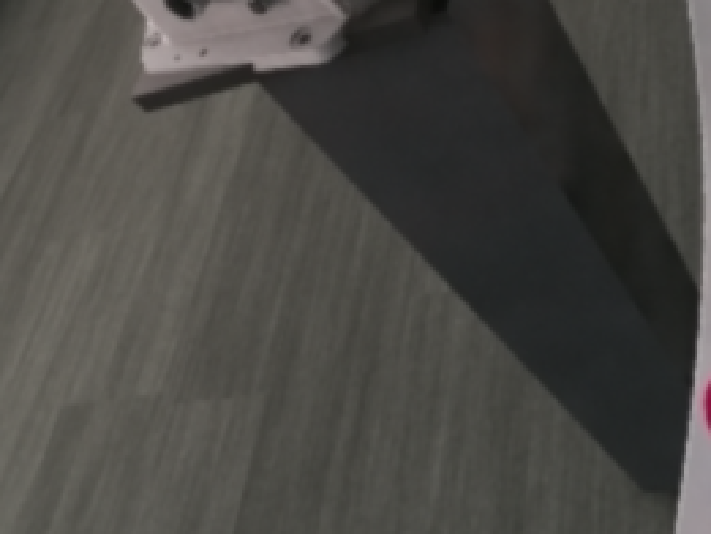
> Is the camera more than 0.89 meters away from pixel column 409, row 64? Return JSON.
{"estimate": false}
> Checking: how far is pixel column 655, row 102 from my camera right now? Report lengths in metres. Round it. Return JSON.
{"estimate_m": 1.5}
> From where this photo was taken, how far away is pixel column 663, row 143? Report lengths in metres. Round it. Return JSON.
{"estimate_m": 1.4}
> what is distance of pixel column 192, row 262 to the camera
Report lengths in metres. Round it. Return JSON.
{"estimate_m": 1.9}
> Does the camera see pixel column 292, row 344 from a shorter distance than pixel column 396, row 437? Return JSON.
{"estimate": false}
